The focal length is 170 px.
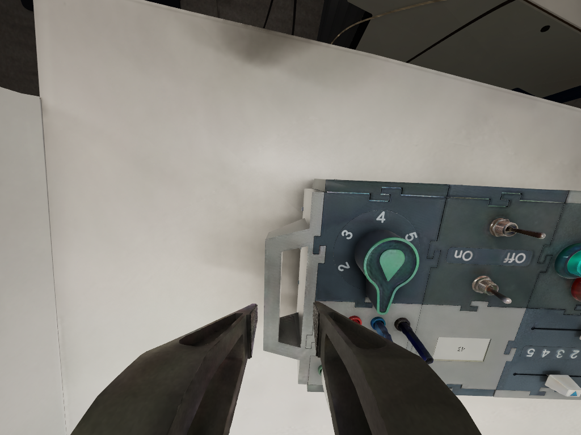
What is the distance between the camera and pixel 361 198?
0.140m

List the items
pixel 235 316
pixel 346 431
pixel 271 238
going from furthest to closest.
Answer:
pixel 271 238 → pixel 235 316 → pixel 346 431

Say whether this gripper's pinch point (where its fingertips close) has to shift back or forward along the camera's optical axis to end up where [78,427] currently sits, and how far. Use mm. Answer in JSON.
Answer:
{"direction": "back", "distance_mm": 77}

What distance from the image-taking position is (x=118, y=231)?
235 millimetres

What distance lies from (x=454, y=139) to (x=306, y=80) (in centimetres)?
19.3

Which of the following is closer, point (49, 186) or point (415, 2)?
point (49, 186)

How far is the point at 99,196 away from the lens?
0.737 feet

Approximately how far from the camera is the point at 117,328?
10.53 inches

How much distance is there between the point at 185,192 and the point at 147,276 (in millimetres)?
139

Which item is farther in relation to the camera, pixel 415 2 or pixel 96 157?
pixel 415 2

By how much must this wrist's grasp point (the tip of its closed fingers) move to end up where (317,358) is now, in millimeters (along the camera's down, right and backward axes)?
(79, 31, -58)

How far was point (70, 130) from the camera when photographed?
20.8cm

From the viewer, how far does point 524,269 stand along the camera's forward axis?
0.505 ft

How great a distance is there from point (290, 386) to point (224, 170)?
36.6 cm

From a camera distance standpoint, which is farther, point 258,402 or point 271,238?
point 258,402

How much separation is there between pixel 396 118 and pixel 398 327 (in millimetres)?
230

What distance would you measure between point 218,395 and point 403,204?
0.165 meters

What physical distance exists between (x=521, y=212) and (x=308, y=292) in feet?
0.628

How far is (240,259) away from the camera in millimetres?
244

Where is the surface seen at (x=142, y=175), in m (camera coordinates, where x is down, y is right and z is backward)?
(-0.053, -0.189, -0.219)

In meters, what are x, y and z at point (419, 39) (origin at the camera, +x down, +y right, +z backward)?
(-0.341, 0.247, -0.330)

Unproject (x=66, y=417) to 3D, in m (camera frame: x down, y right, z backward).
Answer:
(0.358, -0.399, -0.307)

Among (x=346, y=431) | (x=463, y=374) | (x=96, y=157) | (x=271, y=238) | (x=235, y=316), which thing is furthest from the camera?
(x=96, y=157)

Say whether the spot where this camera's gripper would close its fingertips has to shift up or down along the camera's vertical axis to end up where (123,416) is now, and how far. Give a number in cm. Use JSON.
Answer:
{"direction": "up", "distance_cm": 1.7}

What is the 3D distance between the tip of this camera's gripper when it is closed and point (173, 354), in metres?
0.072

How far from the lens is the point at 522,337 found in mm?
169

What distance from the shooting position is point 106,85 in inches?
7.80
